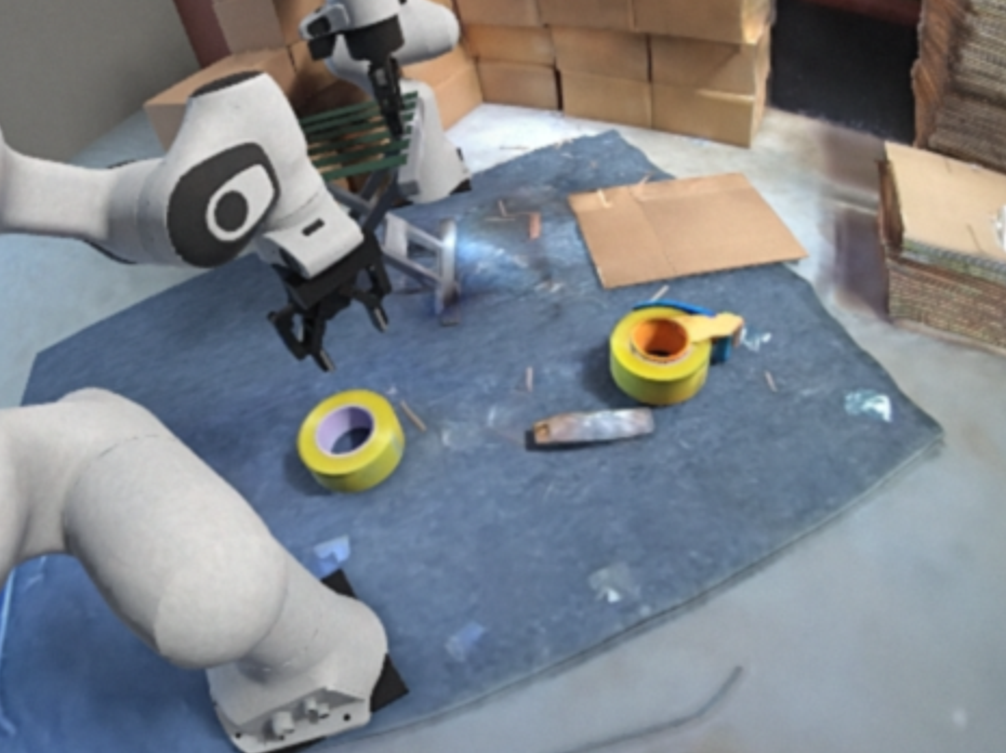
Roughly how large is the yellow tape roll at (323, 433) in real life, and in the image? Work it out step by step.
True size ≈ 12.9 cm
Edge pixels: (305, 464), (395, 420)
Size in pixels = √((395 - 305)² + (464 - 420)²) = 100 px
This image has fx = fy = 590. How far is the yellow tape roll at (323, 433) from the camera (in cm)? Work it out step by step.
Distance = focal length × true size / size in pixels = 590 × 12.9 / 100 = 76.1 cm
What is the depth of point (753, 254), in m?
0.88
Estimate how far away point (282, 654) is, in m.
0.44
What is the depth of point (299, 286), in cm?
48.9
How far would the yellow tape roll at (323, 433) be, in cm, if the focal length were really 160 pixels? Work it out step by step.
Distance = focal length × true size / size in pixels = 160 × 12.9 / 100 = 20.6 cm
